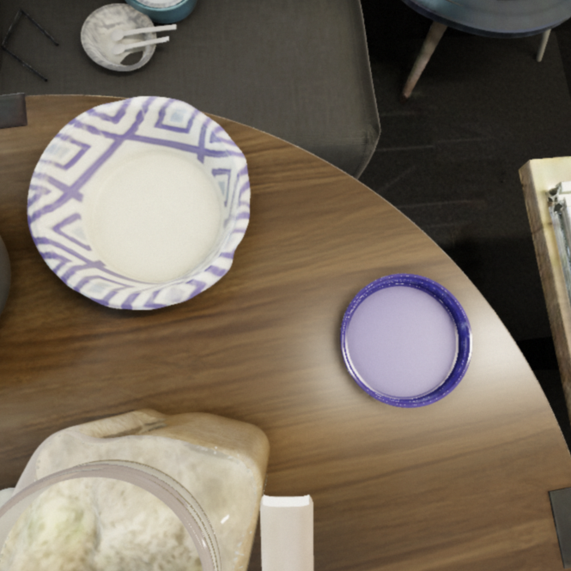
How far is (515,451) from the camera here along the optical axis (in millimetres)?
295

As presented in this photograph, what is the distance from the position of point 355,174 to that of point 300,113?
11.79 inches

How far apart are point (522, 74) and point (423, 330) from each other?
1705 millimetres

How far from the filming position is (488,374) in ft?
1.00

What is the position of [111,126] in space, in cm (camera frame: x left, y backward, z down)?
(12.3, -32.0, -11.2)

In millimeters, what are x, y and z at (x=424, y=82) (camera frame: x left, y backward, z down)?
(-515, -1569, -741)

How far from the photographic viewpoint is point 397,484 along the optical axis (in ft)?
0.96

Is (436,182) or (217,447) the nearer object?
(217,447)

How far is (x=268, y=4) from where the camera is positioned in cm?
112.6

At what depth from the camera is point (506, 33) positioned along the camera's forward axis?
1149 millimetres

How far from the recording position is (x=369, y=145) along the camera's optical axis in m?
1.10

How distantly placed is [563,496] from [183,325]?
0.988ft

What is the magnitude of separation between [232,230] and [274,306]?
65 mm

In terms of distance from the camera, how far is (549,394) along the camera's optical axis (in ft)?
4.38

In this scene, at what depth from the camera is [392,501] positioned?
29.0 centimetres

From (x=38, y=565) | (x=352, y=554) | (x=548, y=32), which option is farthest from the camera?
(x=548, y=32)

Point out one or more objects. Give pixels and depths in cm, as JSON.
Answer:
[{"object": "patterned bowl", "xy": [132, 203], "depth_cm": 33.6}, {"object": "purple lid", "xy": [430, 330], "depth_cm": 31.1}, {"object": "spoon", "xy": [284, 539], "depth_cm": 7.7}]

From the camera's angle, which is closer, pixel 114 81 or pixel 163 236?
pixel 163 236
